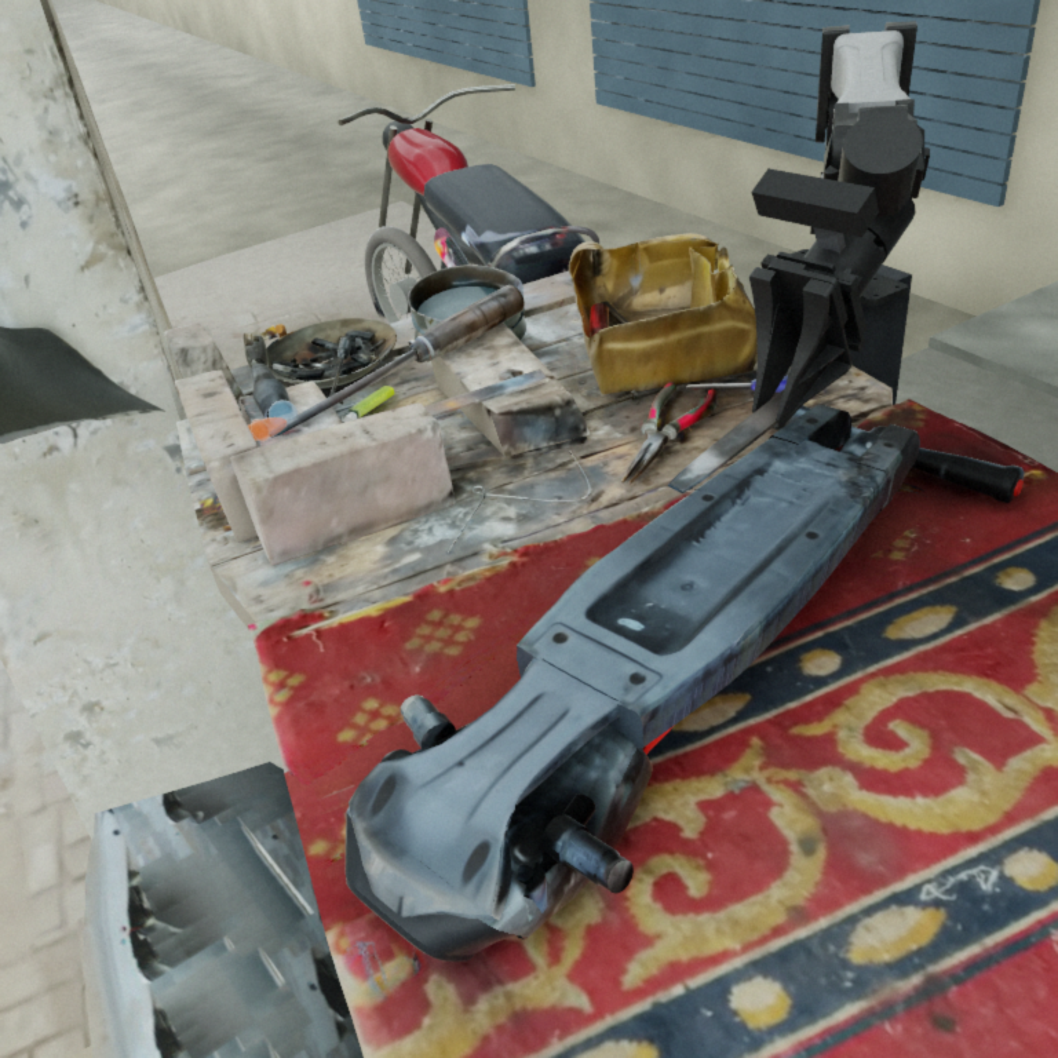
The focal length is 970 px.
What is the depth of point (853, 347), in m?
0.812
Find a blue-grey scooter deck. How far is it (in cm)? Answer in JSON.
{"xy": [521, 823], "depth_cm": 61.1}
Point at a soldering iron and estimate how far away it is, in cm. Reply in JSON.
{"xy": [455, 335], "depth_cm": 114.7}
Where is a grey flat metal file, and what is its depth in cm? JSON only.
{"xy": [768, 418], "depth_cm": 81.4}
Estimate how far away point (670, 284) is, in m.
1.326
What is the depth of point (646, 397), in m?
1.158
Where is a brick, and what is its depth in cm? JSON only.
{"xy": [323, 502], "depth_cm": 95.3}
